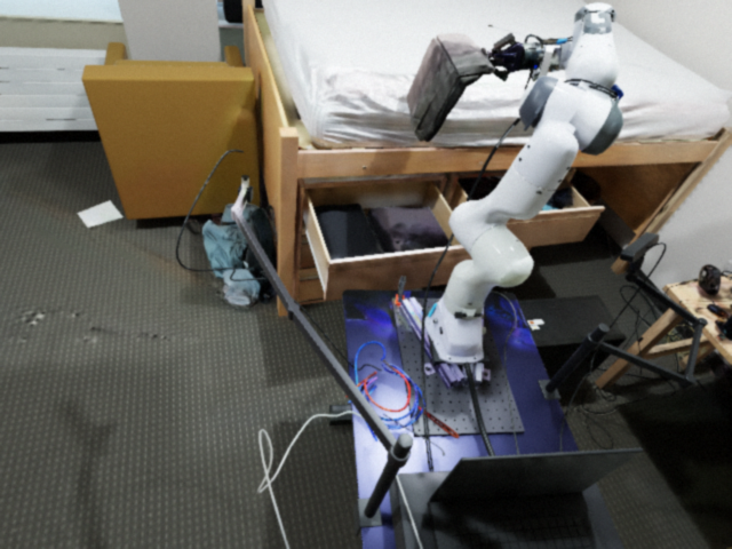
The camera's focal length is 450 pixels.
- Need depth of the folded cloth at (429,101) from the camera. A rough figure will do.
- 132 cm.
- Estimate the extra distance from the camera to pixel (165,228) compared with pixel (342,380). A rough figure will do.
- 172 cm.
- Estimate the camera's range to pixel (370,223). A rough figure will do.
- 197 cm.
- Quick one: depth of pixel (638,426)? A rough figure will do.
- 214 cm.
